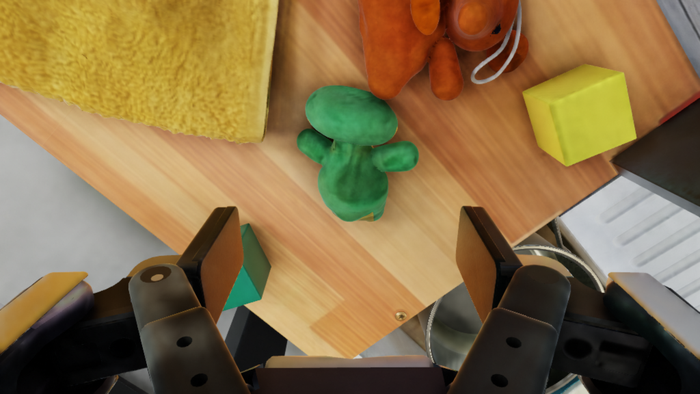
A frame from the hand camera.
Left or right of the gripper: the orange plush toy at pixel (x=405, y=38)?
right
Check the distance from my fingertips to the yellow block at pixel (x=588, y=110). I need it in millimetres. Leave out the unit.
106
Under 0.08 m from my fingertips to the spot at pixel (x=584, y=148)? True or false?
False.
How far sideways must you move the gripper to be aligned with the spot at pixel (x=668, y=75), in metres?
right by 0.145
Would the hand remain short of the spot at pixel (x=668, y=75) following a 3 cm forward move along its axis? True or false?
True.
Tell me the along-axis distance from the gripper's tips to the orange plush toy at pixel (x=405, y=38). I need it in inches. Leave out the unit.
1.3
